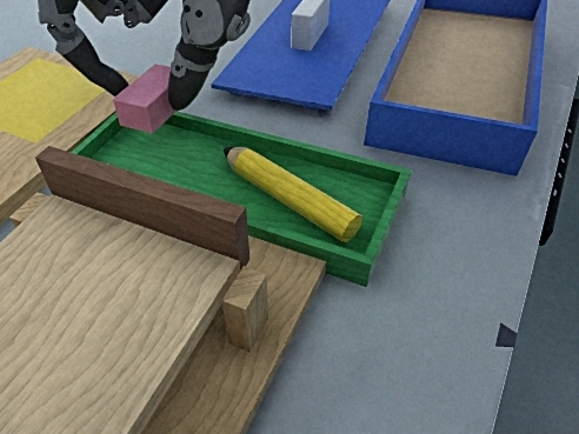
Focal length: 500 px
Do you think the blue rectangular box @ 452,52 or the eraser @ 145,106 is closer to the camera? the eraser
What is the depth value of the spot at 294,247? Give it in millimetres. 209 millimetres
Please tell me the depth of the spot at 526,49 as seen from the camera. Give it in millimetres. 322 millimetres
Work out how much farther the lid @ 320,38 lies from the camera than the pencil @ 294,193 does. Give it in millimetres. 120 millimetres
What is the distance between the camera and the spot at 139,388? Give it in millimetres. 134 millimetres
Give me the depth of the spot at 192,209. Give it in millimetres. 158 millimetres
